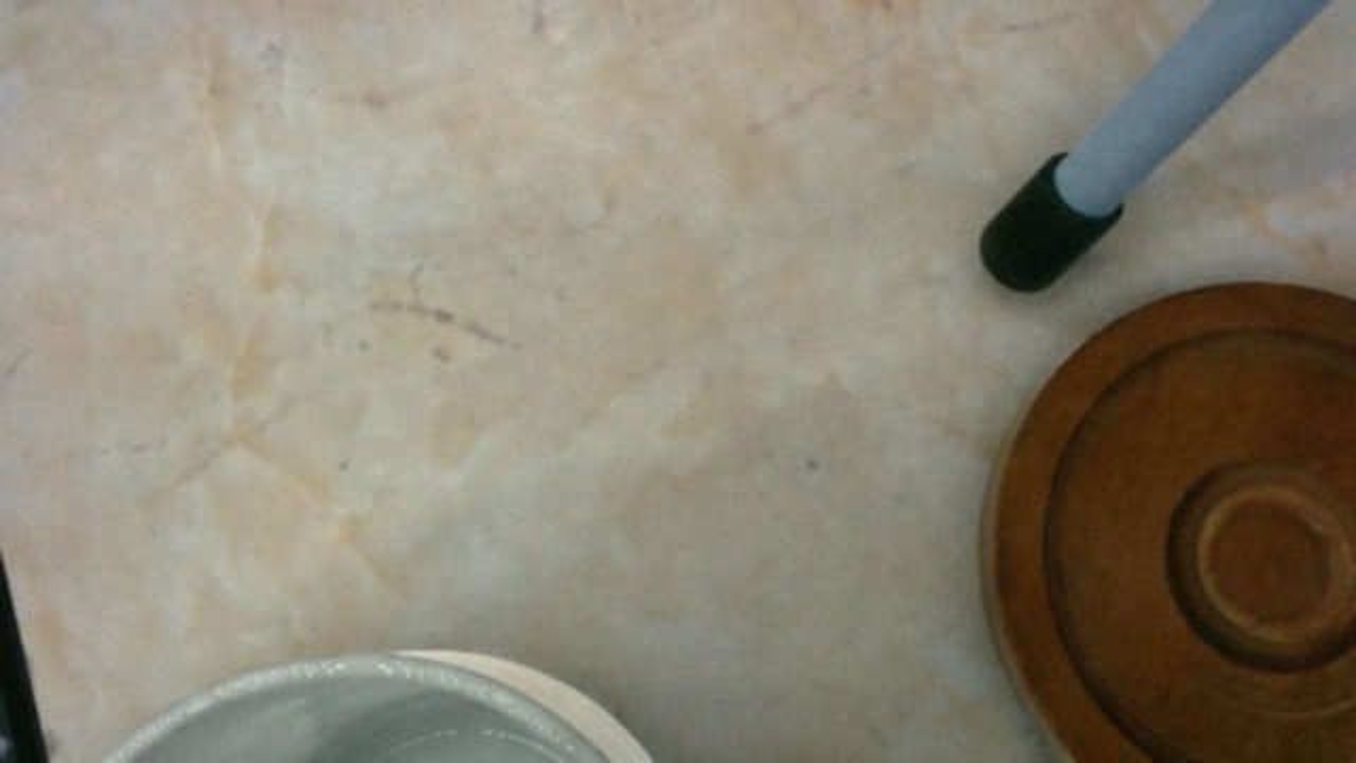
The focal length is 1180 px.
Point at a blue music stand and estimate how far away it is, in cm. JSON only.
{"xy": [1113, 170], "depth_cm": 21.0}
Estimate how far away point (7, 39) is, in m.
0.257
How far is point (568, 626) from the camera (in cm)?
23.2
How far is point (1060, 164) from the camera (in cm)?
22.2
